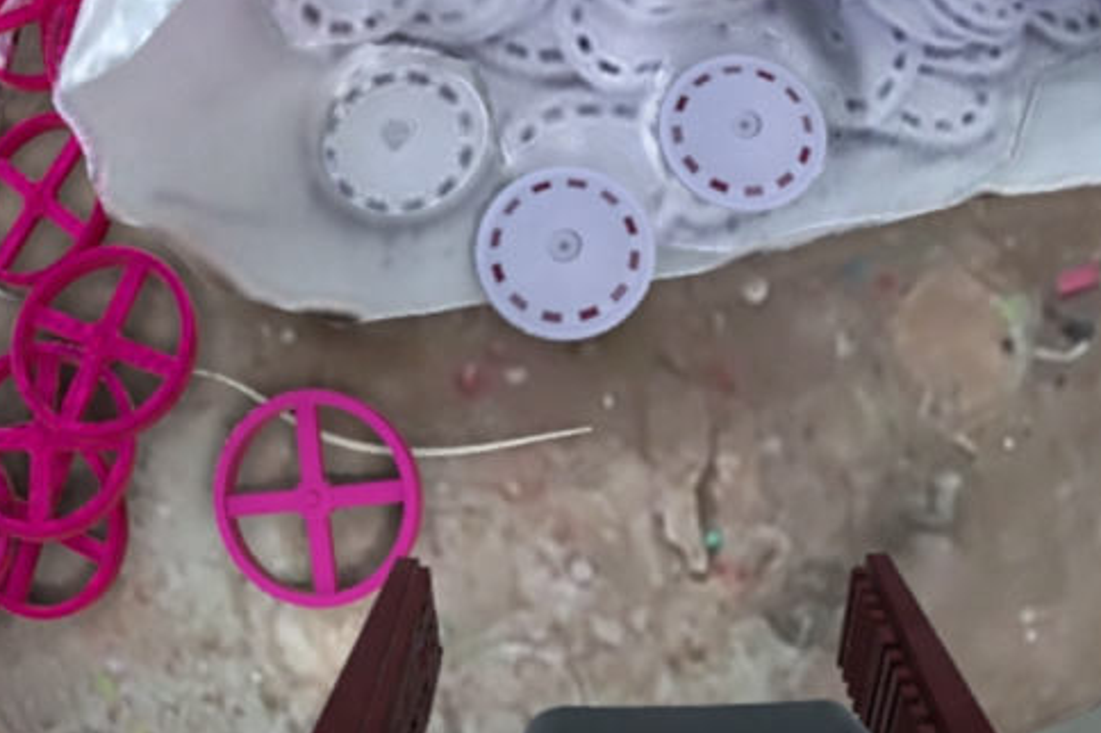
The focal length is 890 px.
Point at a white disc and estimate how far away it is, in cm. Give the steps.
Location: (576, 256)
Edge pixels: (475, 252), (655, 252)
Size in the image = 655 - 475 = 180 px
True size ≈ 5.2 cm
Depth = focal length * true size / size in the image = 890 * 5.2 / 180 = 25.7 cm
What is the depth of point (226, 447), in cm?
24.5
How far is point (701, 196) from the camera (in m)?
0.262
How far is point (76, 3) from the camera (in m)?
0.269
